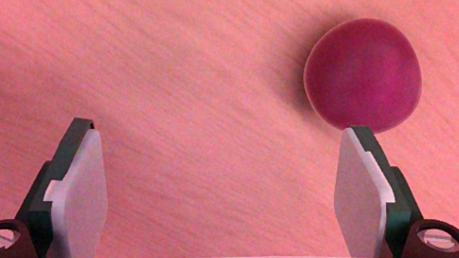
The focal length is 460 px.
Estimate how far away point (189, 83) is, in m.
0.25
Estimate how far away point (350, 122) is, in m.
0.20
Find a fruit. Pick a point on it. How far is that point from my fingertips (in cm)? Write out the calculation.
Where the fingertips would meet: at (218, 156), depth ≈ 15.8 cm
Fruit: at (369, 53), depth ≈ 19.2 cm
Ahead = object depth - fingertip depth = 19.2 - 15.8 = 3.4 cm
Right of the fingertips ≈ 6.3 cm
Down from the fingertips ≈ -3.7 cm
Distance = sqrt(ahead^2 + right^2 + down^2) = sqrt(3.4^2 + 6.3^2 + (-3.7)^2) = 8.1 cm
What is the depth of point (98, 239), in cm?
14.2
